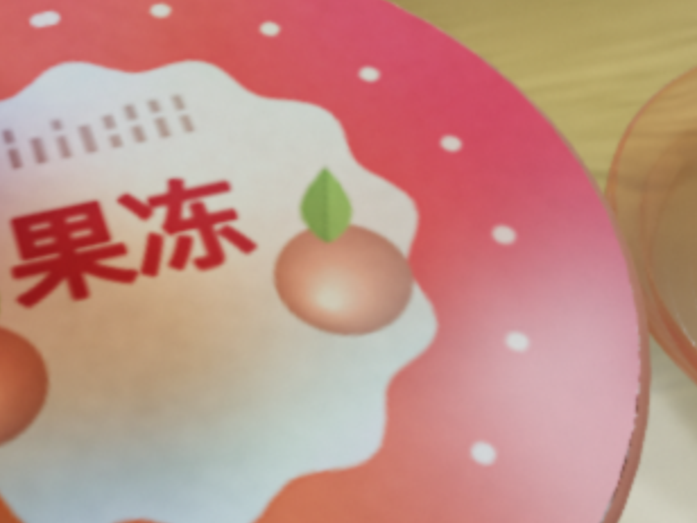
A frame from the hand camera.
The camera is separated from the pink jelly cup at (x=379, y=399) by 10.4 cm.
Checking point (x=130, y=46) against point (x=173, y=510), the farther from the camera turns out to be point (x=130, y=46).
Point (x=440, y=309) has a depth from the camera of 11.0 cm.
In camera coordinates, point (x=496, y=281) has a depth of 11.3 cm.
The camera sees point (x=132, y=159) at a depth of 11.6 cm.
Judging by eye, point (x=354, y=374) is 10.5 cm from the camera.
